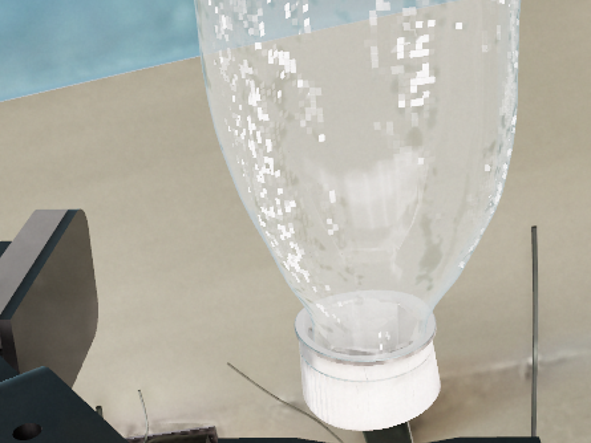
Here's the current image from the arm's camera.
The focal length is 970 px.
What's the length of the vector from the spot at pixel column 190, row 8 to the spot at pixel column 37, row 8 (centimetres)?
That's roughly 3.6 cm.
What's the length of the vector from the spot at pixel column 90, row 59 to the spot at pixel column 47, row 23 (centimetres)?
That's roughly 1.3 cm.
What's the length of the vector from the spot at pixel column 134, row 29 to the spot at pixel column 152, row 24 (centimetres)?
That's roughly 0.4 cm.
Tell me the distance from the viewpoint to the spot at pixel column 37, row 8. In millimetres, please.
Close to 227 mm.
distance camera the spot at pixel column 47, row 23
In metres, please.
It's roughly 0.228 m from the lens.
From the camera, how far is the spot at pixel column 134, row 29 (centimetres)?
The camera is 22.8 cm from the spot at pixel column 134, row 29.
